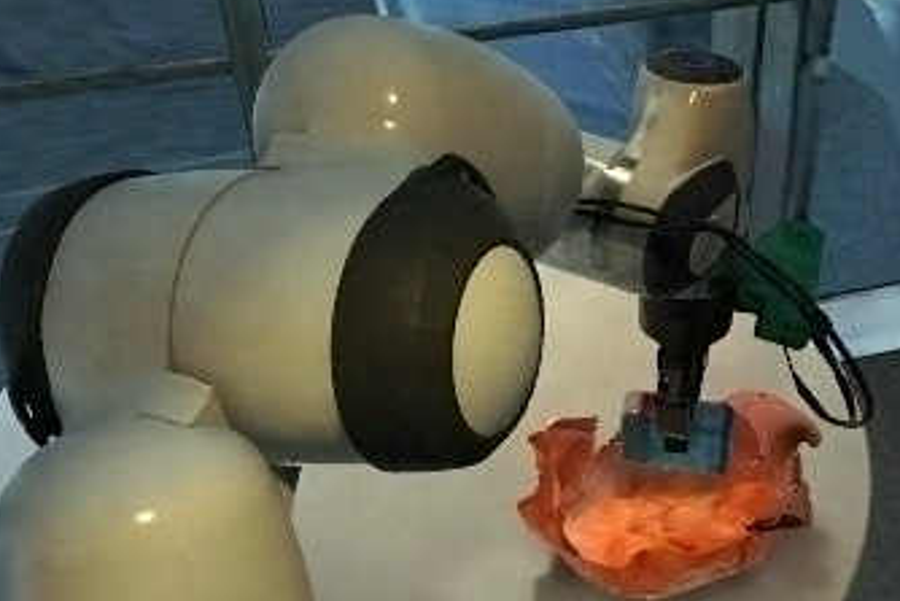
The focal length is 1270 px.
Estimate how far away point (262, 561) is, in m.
0.424
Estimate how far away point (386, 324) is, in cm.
41.8
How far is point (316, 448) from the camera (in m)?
0.454
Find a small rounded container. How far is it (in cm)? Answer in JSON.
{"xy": [718, 462], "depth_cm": 108.0}
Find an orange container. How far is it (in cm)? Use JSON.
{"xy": [691, 513], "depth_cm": 121.1}
